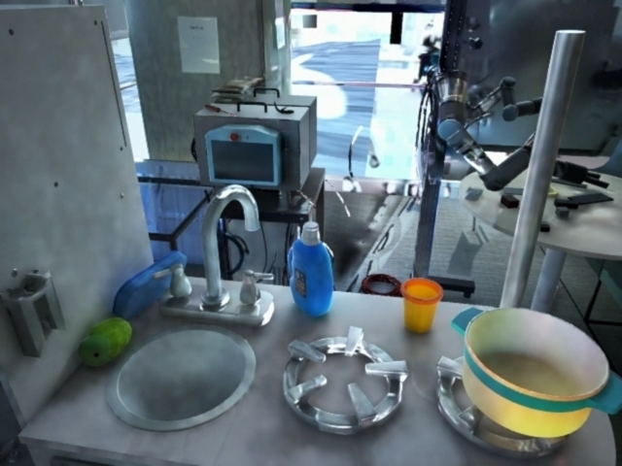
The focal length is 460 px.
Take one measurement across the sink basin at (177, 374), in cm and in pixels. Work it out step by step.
Actual size: about 16.5 cm
Opposite edges: (107, 402), (254, 354)
Apparent size = sqrt((254 - 107)^2 + (402 - 354)^2) = 155 px
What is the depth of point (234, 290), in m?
0.649
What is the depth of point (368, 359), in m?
0.550
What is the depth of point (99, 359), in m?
0.528
